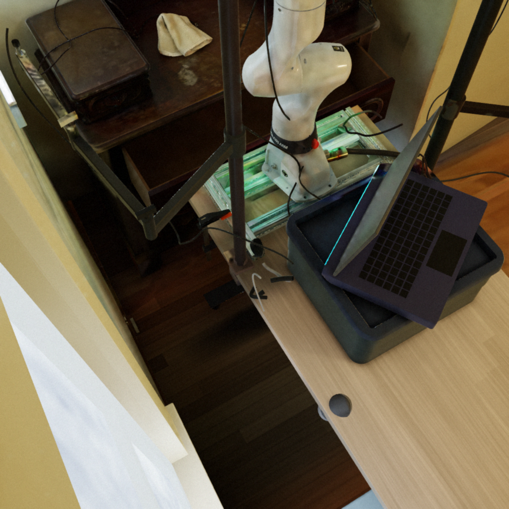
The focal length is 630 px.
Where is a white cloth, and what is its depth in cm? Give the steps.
Position in the image: (177, 29)
Edge pixels: (158, 34), (207, 34)
Apparent size = 207 - 158 = 49 px
True size ≈ 16.1 cm
Depth = focal length · true size / apparent size = 630 · 16.1 / 49 = 207.0 cm
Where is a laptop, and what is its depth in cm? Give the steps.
Position in the image: (396, 222)
Edge pixels: (367, 186), (474, 235)
Apparent size = √((474 - 367)² + (235 - 186)²) = 118 px
True size ≈ 26.8 cm
Depth = focal length · true size / apparent size = 630 · 26.8 / 118 = 143.1 cm
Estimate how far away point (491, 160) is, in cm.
284.7
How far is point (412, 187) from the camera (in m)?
1.494
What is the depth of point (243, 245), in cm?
155.3
